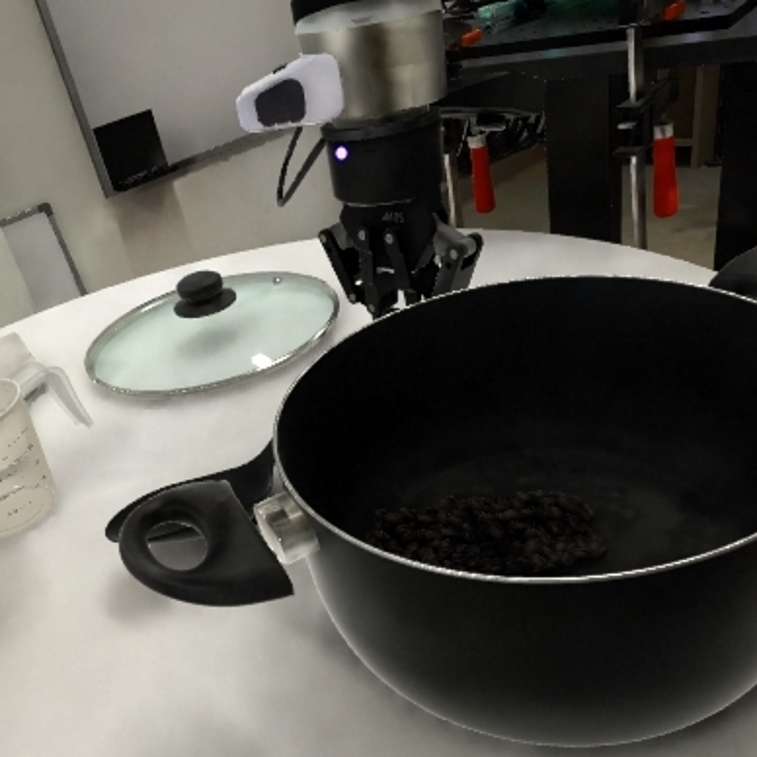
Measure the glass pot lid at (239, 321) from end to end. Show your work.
Actual span ~ 24.5 cm
Endpoints: (84, 366), (337, 294)
Span in the image = sqrt((337 - 84)**2 + (366 - 294)**2) = 263 px
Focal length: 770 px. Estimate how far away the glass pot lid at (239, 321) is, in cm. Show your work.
Depth = focal length * actual span / span in the image = 770 * 24.5 / 263 = 71.7 cm
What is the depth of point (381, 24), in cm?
42.4
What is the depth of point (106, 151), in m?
2.080
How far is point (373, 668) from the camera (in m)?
0.337
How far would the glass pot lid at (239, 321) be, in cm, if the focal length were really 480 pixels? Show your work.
Depth = focal length * actual span / span in the image = 480 * 24.5 / 263 = 44.7 cm
